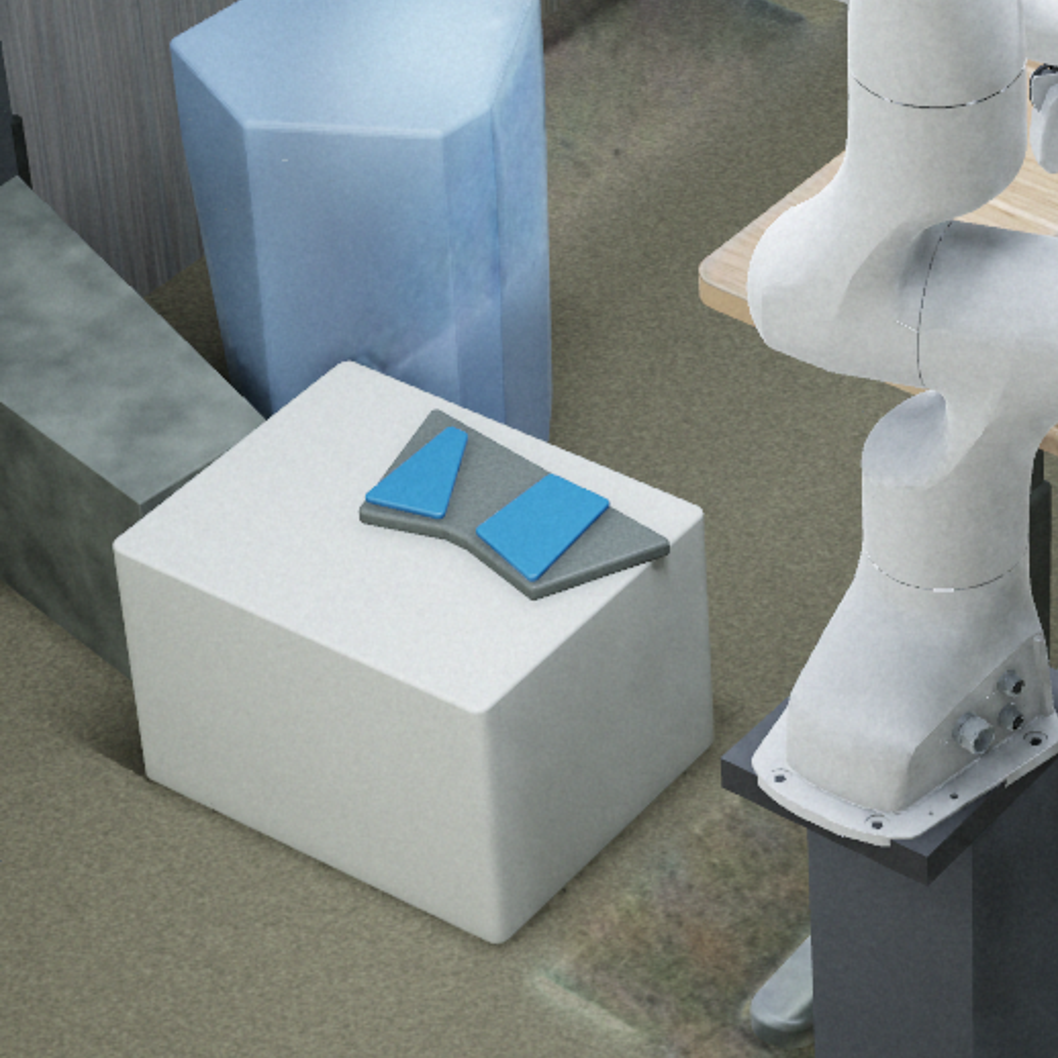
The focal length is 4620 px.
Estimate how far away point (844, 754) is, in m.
3.04
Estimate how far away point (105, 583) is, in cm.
444.3
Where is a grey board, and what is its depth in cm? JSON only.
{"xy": [491, 491], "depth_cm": 425.6}
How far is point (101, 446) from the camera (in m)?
4.38
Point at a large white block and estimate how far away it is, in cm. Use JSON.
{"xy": [409, 642], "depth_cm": 410.9}
